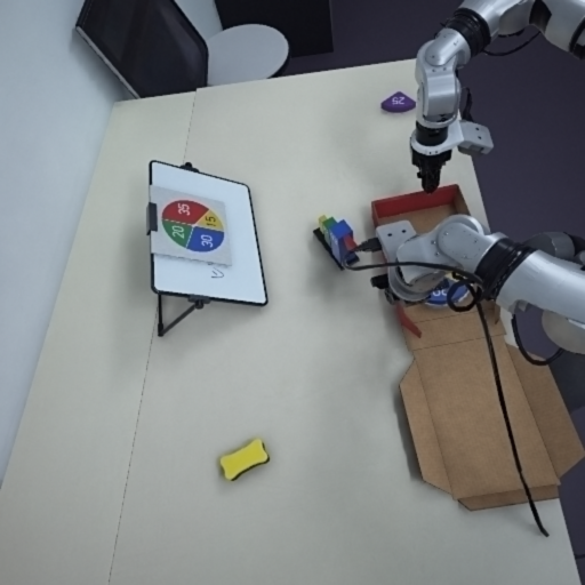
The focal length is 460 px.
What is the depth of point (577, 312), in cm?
41.2
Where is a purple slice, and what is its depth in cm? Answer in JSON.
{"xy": [392, 103], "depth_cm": 99.5}
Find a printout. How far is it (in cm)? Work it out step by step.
Position in the image: (189, 231)
Opposite edges: (146, 218), (228, 231)
Size in pixels = √((228 - 146)² + (231 - 218)²) = 83 px
Physical size ≈ 14.9 cm
Depth = focal length · physical size / size in pixels = 460 · 14.9 / 83 = 82.6 cm
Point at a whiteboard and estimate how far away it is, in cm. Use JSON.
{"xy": [245, 245], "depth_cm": 86.2}
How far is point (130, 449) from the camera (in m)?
0.741
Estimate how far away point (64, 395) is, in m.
0.806
